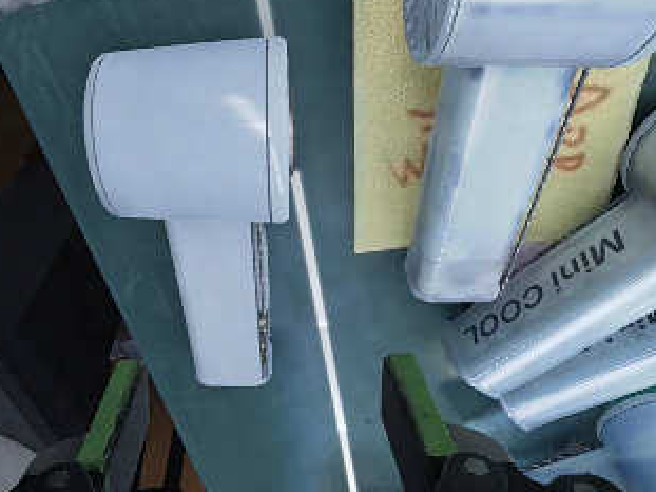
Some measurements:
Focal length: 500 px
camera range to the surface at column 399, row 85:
19 centimeters.
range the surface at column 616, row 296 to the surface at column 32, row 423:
31 centimeters.
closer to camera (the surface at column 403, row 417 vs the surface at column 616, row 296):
The surface at column 403, row 417.
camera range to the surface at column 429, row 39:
15 centimeters.
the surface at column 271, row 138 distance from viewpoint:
14 centimeters.
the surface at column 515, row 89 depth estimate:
16 centimeters.
